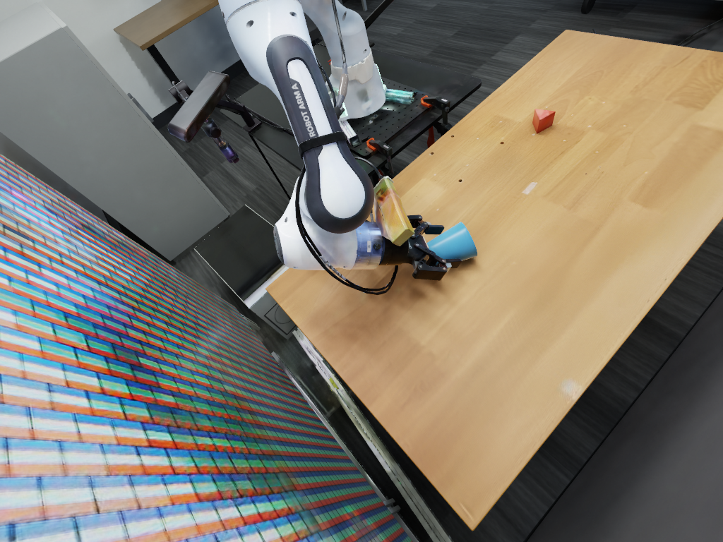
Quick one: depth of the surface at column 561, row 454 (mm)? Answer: 1062
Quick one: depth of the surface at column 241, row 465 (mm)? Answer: 551
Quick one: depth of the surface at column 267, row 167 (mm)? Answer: 2328
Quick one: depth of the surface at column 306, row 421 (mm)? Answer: 1016
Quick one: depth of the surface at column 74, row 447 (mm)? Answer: 336
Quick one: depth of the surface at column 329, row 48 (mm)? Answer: 872
